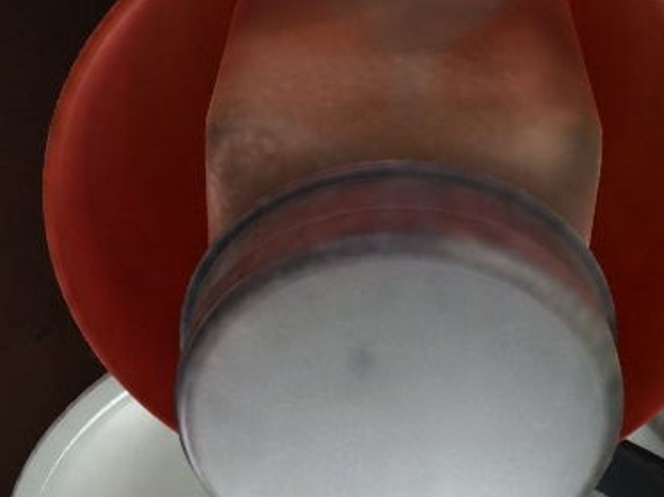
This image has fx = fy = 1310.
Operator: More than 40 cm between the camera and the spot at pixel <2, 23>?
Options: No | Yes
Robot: No
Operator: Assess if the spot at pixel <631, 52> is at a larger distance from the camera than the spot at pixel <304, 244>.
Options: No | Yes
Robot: Yes
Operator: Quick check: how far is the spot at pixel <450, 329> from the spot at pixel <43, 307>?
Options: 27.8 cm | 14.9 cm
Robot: 14.9 cm
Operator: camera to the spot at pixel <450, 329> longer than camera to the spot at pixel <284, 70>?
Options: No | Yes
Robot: No
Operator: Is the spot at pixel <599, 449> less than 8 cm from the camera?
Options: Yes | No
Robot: No
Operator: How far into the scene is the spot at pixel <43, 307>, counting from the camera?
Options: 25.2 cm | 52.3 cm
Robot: 25.2 cm
